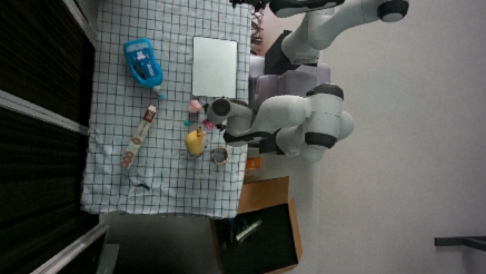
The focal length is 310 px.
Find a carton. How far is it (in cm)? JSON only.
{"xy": [278, 218], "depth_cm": 200.2}
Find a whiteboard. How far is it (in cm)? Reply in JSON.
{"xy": [219, 81], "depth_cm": 157.4}
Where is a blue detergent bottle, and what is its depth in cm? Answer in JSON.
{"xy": [144, 49], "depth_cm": 143.0}
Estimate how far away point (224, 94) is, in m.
1.579
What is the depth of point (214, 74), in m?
1.567
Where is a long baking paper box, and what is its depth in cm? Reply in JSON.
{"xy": [135, 140], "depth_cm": 143.4}
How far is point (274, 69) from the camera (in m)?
1.856
